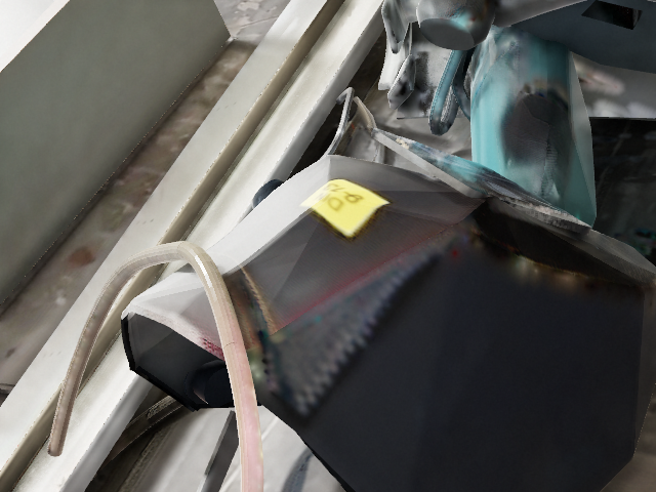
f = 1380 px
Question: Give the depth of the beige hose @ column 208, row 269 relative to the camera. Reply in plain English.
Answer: Approximately 62.5 cm.

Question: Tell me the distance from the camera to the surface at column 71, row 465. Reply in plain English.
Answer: Approximately 86.2 cm.

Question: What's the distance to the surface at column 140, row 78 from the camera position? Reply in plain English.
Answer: Close to 110.9 cm.

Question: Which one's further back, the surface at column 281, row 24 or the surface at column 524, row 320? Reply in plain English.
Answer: The surface at column 281, row 24 sits farther back.

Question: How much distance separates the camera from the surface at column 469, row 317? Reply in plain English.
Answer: 62.9 cm or so.

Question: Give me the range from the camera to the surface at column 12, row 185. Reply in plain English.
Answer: Around 102.6 cm.

